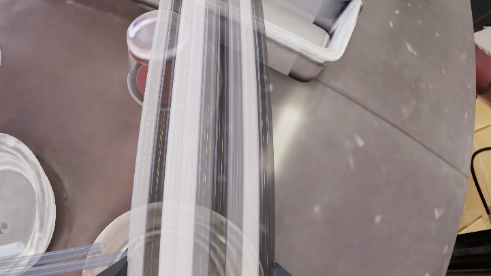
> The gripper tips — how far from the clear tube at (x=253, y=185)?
About 3.9 centimetres
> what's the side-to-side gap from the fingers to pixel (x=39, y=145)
Left: 12.7 centimetres
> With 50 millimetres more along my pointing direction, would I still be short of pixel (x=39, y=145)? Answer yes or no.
Yes
